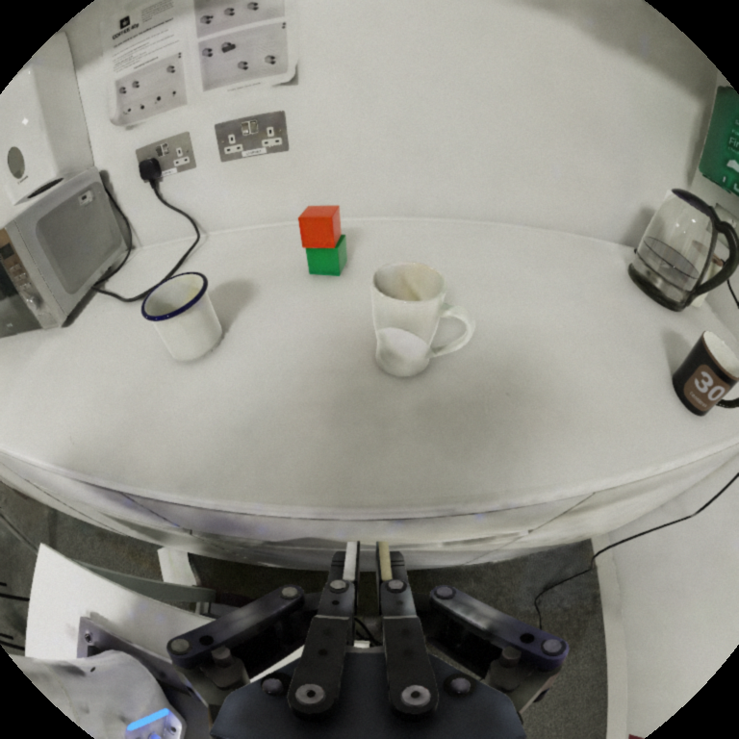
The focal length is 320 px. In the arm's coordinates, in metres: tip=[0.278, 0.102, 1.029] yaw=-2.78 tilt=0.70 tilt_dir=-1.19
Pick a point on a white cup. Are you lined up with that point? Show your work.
White cup: at (183, 336)
Where the gripper would land if lowered straight down: (373, 588)
Gap right in the picture: about -0.221 m
Gap up in the picture: about 0.222 m
Picture right, in the arm's axes = (cos(yaw), sin(yaw)) = (cos(-2.78), sin(-2.78)) = (-0.935, -0.354)
Picture up, in the arm's axes = (-sin(yaw), cos(yaw)) = (0.354, -0.935)
Move = gap right * picture right + gap up * picture up = -0.221 * (-0.935, -0.354) + 0.222 * (0.354, -0.935) = (0.285, -0.129) m
Target = tip + move = (0.278, 0.102) + (0.285, -0.129) = (0.563, -0.027) m
Length of the move = sqrt(0.285^2 + (-0.129)^2) = 0.313 m
Lined up (within 0.02 m)? 0.313 >= 0.02, so no
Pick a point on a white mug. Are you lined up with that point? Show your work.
White mug: at (411, 318)
Where the gripper would land if lowered straight down: (373, 588)
Gap right in the picture: about 0.036 m
Gap up in the picture: about 0.192 m
Picture right, in the arm's axes = (cos(yaw), sin(yaw)) = (cos(-2.78), sin(-2.78)) = (-0.935, -0.354)
Picture up, in the arm's axes = (-sin(yaw), cos(yaw)) = (0.354, -0.935)
Move = gap right * picture right + gap up * picture up = 0.036 * (-0.935, -0.354) + 0.192 * (0.354, -0.935) = (0.034, -0.192) m
Target = tip + move = (0.278, 0.102) + (0.034, -0.192) = (0.312, -0.090) m
Length of the move = sqrt(0.034^2 + (-0.192)^2) = 0.195 m
Lined up (within 0.02 m)? 0.195 >= 0.02, so no
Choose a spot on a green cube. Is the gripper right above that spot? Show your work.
Green cube: at (329, 264)
Where the gripper would land if lowered straight down: (373, 588)
Gap right in the picture: about -0.062 m
Gap up in the picture: about 0.396 m
Picture right, in the arm's axes = (cos(yaw), sin(yaw)) = (cos(-2.78), sin(-2.78)) = (-0.935, -0.354)
Picture up, in the arm's axes = (-sin(yaw), cos(yaw)) = (0.354, -0.935)
Move = gap right * picture right + gap up * picture up = -0.062 * (-0.935, -0.354) + 0.396 * (0.354, -0.935) = (0.198, -0.348) m
Target = tip + move = (0.278, 0.102) + (0.198, -0.348) = (0.476, -0.246) m
Length of the move = sqrt(0.198^2 + (-0.348)^2) = 0.400 m
Lined up (within 0.02 m)? 0.400 >= 0.02, so no
